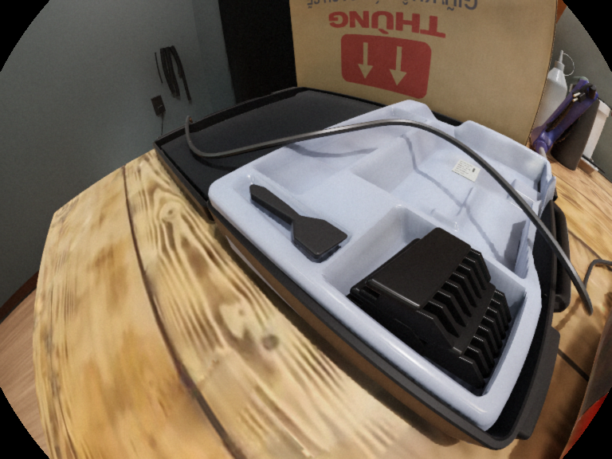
quick check: the purple glue gun seen at (539, 139) or the black comb attachments seen at (417, 281) closer to cam?
The black comb attachments
Which is closer: the point at (127, 189), the small black cleaning brush seen at (320, 241)?
The small black cleaning brush seen at (320, 241)
What margin of depth does the point at (446, 164) have over the point at (520, 344) (centimetres)?
~13.5 cm
Who's farther from the camera here, the point at (385, 428) or the point at (307, 186)?
The point at (307, 186)
how far apart the small black cleaning brush seen at (320, 241) and the purple glue gun seen at (539, 139)
(in centimetres)
~47.1 cm
I'm wondering how far the black comb attachments seen at (417, 281) is from the point at (127, 189). (in centimetres)
~32.0 cm
For this image, is the point at (316, 46) less than 20 cm away from the camera?
No
